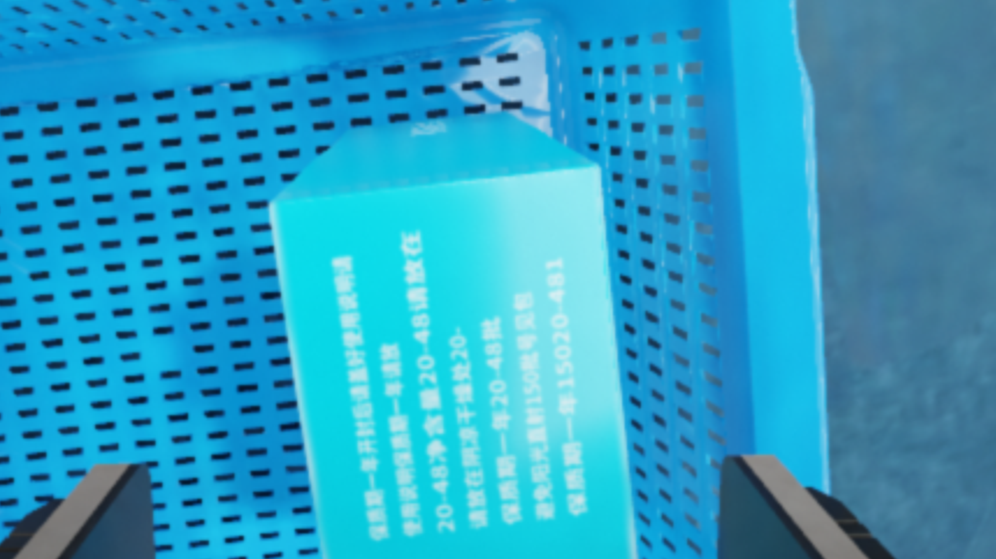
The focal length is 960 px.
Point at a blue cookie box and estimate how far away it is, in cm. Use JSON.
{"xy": [477, 523], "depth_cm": 15.6}
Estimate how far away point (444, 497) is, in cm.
15.5
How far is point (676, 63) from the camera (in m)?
0.230
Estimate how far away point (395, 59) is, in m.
0.301
